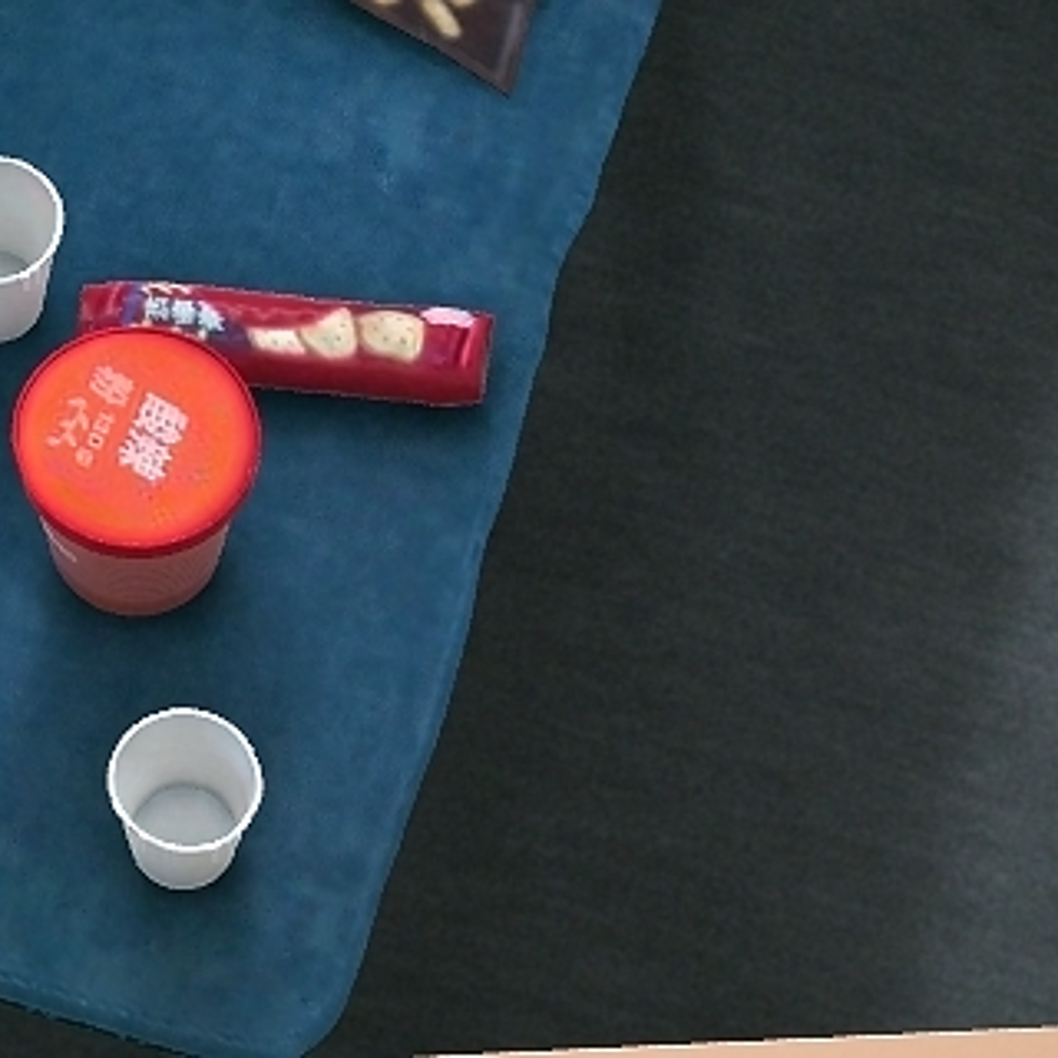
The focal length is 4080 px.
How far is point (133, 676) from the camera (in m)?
2.022
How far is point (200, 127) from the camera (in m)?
2.147
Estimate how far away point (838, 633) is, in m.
2.884
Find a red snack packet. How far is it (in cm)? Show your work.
Position in the image: (391, 348)
Edge pixels: (77, 324), (488, 361)
Apparent size = √((488 - 77)² + (361 - 324)²) = 413 px
Physical size ≈ 20.9 cm
Depth = focal length × physical size / apparent size = 4080 × 20.9 / 413 = 206.5 cm
